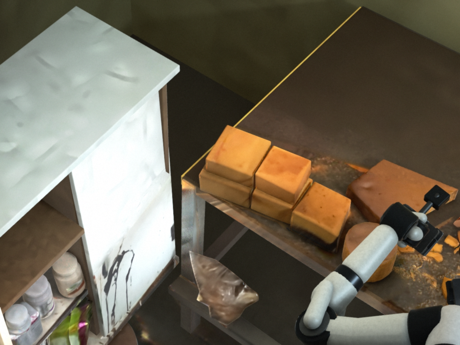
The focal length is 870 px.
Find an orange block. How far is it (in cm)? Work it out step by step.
Position in the image: (272, 175)
Edges: (261, 163), (304, 185)
Size in pixels = √((304 − 261)² + (185 − 163)²) = 48 px
Real size ≈ 12.6 cm
Distance = focal length × real size / size in pixels = 870 × 12.6 / 48 = 228.4 cm
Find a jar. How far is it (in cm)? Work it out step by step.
Position in the image: (67, 281)
Edges: (54, 279), (81, 270)
Size in pixels = √((81 − 54)² + (279 − 270)²) = 28 px
Real size ≈ 7.0 cm
Distance = focal length × real size / size in pixels = 870 × 7.0 / 28 = 217.5 cm
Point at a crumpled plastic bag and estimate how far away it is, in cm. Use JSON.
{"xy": [217, 285], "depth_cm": 251.1}
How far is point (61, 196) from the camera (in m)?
1.990
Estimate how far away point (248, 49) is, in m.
3.461
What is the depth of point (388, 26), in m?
2.778
